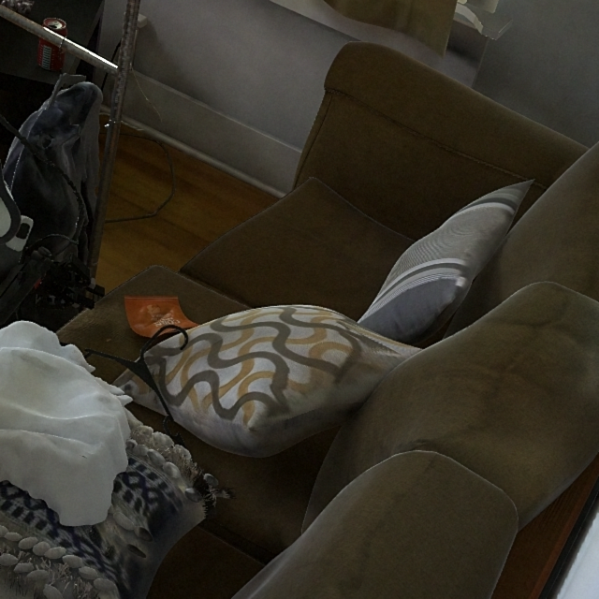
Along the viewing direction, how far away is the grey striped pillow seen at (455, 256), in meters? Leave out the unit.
2.50
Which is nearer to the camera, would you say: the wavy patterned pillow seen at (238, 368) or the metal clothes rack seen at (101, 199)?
wavy patterned pillow
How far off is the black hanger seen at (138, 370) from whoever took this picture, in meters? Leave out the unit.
2.27
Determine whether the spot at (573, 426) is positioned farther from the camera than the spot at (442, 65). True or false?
false
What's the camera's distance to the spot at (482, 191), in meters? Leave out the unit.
2.95
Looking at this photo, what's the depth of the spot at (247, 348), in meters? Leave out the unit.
2.19
